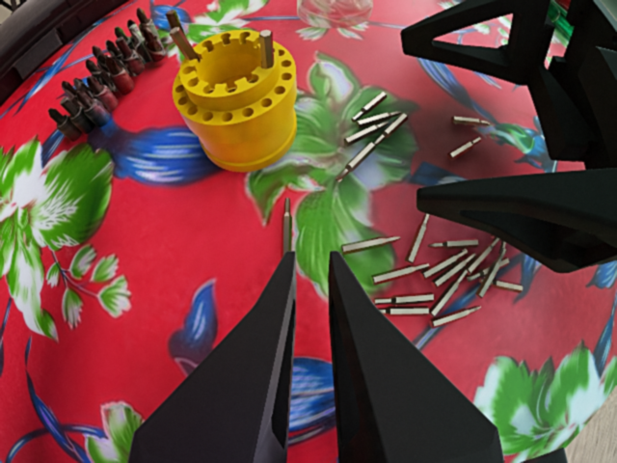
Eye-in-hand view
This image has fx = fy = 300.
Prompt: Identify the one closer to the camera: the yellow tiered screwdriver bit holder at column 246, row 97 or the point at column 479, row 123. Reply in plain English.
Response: The yellow tiered screwdriver bit holder at column 246, row 97.

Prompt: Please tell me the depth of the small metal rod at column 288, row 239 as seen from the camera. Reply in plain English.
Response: Maybe 12.5 cm.

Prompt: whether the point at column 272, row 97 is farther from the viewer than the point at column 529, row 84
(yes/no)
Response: No.

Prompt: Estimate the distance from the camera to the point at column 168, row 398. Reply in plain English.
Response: Depth: 3.9 cm.

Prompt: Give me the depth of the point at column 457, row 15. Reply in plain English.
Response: 9.4 cm, roughly.

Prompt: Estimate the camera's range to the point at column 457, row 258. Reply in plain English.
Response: 12.4 cm, roughly.

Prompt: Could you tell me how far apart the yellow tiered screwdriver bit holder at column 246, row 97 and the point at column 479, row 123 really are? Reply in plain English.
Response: Just about 13.1 cm.

